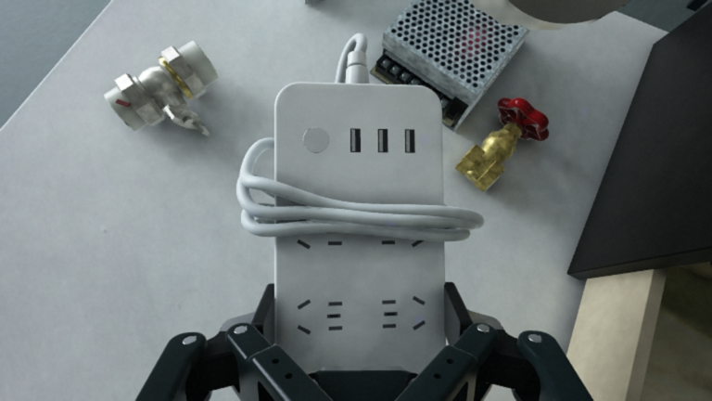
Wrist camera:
Question: How much more distant than the white power strip at (359, 299) is the brass valve at (485, 164)? A rough figure will do.
Answer: Something like 13cm.

Question: What depth would a depth sensor at the camera report for the surface at (6, 18)? A rough figure will do.
Answer: Close to 125cm.

Question: Can you tell how far the silver metal pipe fitting at (190, 71) is from the camera? A rough figure will do.
Answer: Approximately 32cm.

Question: Depth check: is the surface at (678, 18) in front of the surface at (192, 128) from the camera's point of view? Answer yes or no.
Answer: No.

Question: depth check: the surface at (701, 178) vs the surface at (155, 71), which is farther
Answer: I think the surface at (155, 71).

Question: Could you work out the distance between the surface at (369, 147) and the surface at (6, 18)? A rough figure will do.
Answer: Estimated: 166cm.

Question: Distance of the surface at (369, 147) from the lens? A rough figure will do.
Answer: I'd estimate 19cm.

Question: Guess how far the surface at (616, 311) is from the lens. A rough figure will do.
Answer: Maybe 26cm.

